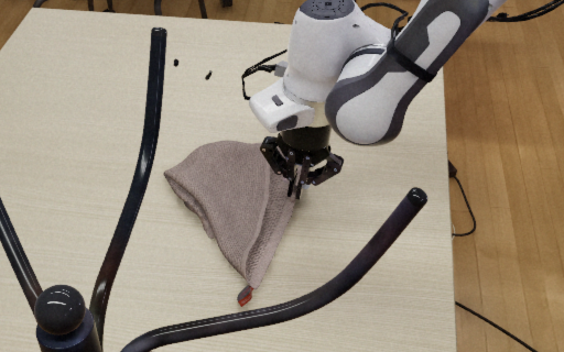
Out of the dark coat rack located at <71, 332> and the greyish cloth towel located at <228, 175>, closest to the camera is the dark coat rack.
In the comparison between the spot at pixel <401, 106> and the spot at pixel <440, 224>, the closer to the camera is the spot at pixel <401, 106>.
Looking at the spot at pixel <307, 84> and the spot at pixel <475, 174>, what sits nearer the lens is the spot at pixel <307, 84>.
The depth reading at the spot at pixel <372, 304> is 1.11 meters.
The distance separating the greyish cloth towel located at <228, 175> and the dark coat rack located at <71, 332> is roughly 0.78 meters.
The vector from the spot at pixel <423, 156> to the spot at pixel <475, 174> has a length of 1.10 meters.
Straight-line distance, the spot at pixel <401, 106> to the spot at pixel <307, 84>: 0.16 meters.
